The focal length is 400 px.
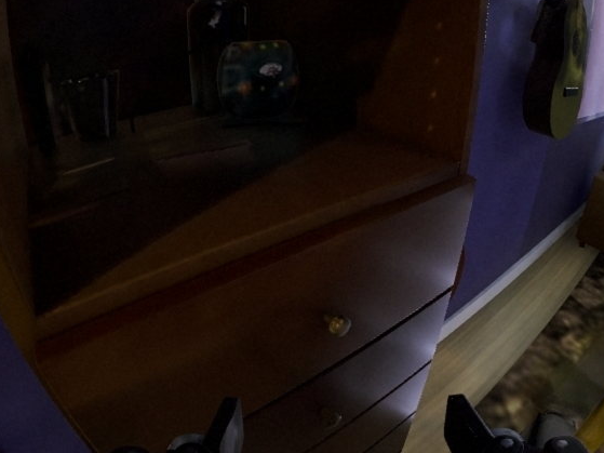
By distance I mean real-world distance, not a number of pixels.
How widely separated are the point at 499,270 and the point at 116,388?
6.308 ft

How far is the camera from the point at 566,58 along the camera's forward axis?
0.960 meters

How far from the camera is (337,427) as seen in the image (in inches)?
14.40

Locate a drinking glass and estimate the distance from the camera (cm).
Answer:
[101,122], 41.0 cm

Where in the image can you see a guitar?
[546,84]

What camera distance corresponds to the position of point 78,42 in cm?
42.1

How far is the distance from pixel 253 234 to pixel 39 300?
12.7 cm

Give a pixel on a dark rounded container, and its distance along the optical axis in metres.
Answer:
(273, 66), 0.417 metres

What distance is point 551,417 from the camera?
115.4 centimetres

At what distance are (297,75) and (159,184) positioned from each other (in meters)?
0.238

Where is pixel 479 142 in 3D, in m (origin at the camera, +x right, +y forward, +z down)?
(0.558, 1.152, -0.273)

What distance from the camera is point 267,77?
1.373 feet

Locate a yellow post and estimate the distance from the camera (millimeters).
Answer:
[600,424], 516 millimeters

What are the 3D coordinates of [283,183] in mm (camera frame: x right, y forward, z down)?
(-14, 291, -32)

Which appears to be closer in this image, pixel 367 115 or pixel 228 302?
pixel 228 302

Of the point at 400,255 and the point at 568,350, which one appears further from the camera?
the point at 568,350

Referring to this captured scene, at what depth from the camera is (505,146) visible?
1.285 m

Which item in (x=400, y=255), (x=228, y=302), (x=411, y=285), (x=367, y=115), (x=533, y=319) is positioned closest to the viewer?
(x=228, y=302)

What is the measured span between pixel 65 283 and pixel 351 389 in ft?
0.872

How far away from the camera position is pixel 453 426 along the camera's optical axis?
13.4 cm

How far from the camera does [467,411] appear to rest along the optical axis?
0.128 metres
